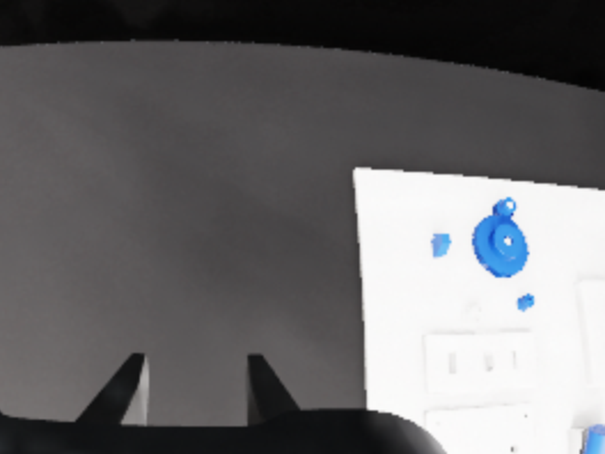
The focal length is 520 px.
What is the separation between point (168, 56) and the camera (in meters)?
0.519

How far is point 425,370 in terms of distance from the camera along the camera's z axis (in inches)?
16.63

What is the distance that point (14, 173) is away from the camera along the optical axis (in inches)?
17.27

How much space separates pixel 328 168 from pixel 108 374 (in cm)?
27.5

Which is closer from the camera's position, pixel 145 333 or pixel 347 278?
pixel 145 333

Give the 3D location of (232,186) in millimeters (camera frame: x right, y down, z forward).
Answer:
(-64, -37, 470)

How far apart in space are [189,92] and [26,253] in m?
0.226

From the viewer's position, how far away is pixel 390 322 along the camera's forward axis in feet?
1.437

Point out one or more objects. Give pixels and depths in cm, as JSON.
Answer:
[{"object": "large blue gear", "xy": [489, 241], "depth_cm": 47.4}]

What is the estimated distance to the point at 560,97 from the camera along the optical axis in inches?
23.55

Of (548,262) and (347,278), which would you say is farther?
(548,262)

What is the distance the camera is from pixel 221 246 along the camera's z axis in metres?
0.445

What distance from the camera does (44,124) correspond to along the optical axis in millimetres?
464

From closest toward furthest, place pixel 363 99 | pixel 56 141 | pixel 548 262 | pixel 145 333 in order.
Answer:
pixel 145 333
pixel 56 141
pixel 548 262
pixel 363 99

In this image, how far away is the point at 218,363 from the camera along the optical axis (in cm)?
40.6

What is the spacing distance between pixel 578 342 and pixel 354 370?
23.9cm

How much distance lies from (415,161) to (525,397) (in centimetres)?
25.2

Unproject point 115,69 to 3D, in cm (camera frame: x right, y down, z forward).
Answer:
(-19.2, -16.8, 50.2)
